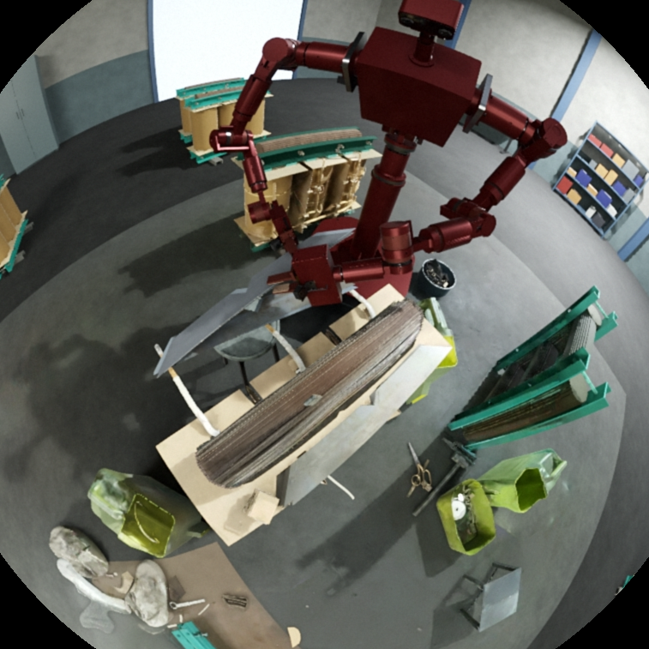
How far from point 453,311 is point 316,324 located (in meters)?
0.87

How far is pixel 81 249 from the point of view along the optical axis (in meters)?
1.42

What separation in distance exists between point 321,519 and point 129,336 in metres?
1.28

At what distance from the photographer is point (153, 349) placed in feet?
3.91

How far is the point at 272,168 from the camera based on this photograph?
1.13 meters

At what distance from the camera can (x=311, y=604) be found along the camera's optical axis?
0.72 metres

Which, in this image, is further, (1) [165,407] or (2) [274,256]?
(2) [274,256]

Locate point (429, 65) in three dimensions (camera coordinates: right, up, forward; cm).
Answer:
(24.2, 60.1, 40.2)

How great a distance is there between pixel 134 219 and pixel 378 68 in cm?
197.6

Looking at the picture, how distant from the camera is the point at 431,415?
1.24m

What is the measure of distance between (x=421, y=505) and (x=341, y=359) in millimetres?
926

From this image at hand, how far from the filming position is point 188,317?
1.31 m

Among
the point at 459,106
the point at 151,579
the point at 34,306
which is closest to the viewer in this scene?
the point at 459,106

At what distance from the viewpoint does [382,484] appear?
1.04 m

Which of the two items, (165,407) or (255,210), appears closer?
(255,210)

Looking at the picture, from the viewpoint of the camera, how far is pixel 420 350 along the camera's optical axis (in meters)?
0.73

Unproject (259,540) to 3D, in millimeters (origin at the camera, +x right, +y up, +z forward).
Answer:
(-265, -876, 852)
